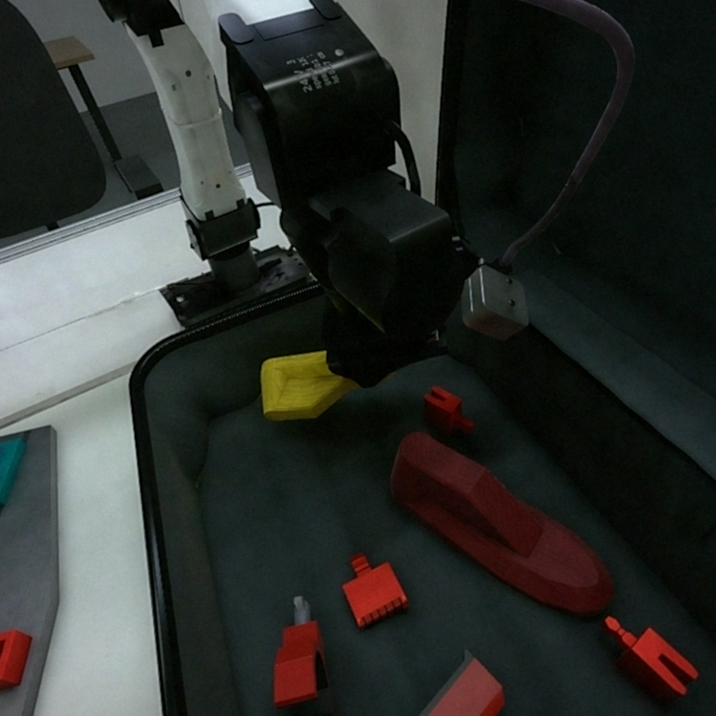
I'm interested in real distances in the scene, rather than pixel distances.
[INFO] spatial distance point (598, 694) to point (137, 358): 588 mm
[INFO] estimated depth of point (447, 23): 393 mm
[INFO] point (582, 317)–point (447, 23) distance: 270 mm
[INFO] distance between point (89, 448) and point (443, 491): 406 mm
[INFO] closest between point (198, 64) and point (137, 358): point (198, 64)
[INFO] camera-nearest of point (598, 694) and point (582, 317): point (598, 694)
